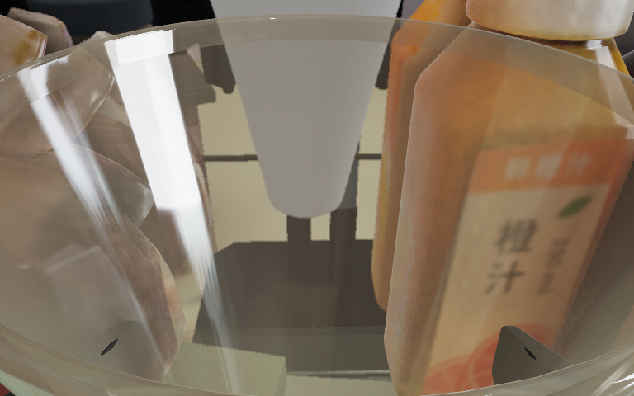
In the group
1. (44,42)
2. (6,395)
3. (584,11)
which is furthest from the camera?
(44,42)

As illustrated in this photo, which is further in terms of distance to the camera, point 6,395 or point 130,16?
point 130,16

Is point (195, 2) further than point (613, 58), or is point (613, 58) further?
point (195, 2)

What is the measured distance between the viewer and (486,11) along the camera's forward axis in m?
0.121

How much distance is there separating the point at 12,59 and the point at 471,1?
13.0cm

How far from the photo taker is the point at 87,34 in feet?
0.496

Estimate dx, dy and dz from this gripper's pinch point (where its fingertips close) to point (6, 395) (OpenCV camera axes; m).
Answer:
(-0.047, -0.003, -0.035)

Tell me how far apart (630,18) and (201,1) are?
11.6cm

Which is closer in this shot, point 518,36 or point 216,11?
point 518,36

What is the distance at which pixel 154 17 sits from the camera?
0.149m

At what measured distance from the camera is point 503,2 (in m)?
0.116

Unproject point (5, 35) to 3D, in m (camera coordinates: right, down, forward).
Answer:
(-0.091, -0.048, 0.142)

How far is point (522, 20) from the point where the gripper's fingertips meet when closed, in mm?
89

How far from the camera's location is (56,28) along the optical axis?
150 millimetres

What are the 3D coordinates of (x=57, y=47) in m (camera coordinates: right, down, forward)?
(-0.082, -0.047, 0.153)

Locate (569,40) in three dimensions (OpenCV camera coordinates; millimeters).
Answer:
(60, -38, 116)

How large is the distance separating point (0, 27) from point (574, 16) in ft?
0.507

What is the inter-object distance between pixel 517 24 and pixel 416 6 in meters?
0.042

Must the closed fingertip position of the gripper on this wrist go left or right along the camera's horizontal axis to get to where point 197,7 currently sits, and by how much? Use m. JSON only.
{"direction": "left", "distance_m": 0.037}

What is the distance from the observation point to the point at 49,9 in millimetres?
147

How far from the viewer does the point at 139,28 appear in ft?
0.495

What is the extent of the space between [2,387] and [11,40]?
0.319 feet

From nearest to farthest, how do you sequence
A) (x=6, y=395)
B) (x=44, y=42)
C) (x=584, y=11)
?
1. (x=6, y=395)
2. (x=584, y=11)
3. (x=44, y=42)

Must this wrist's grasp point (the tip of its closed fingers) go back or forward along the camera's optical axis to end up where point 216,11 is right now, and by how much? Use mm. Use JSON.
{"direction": "forward", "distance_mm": 41}

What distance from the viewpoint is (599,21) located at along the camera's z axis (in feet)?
0.366

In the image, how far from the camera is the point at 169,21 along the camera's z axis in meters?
0.150

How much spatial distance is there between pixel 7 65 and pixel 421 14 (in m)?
0.124
